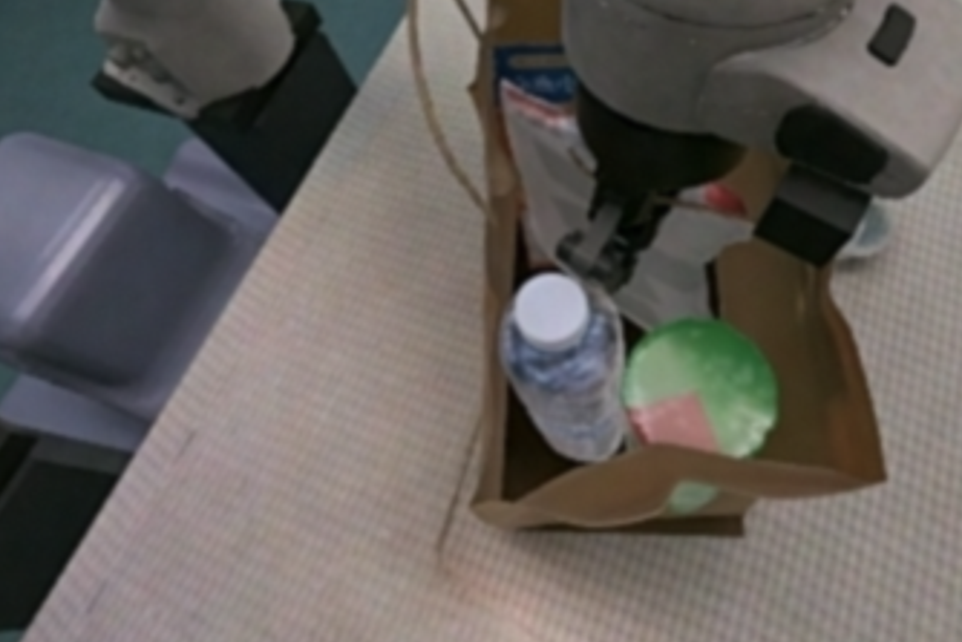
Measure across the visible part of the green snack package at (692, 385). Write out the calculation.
Actual span ≈ 6.6 cm
Opposite edges: (622, 382), (777, 390)
Span in the image = √((777 − 622)² + (390 − 382)²) = 155 px
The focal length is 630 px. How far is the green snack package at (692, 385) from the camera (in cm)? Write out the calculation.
Depth = focal length × actual span ÷ span in the image = 630 × 6.6 ÷ 155 = 26.8 cm
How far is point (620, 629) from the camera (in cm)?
41.6
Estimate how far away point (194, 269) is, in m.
0.734
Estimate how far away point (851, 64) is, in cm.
17.4
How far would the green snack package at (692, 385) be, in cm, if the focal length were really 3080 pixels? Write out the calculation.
Depth = focal length × actual span ÷ span in the image = 3080 × 6.6 ÷ 155 = 131.1 cm
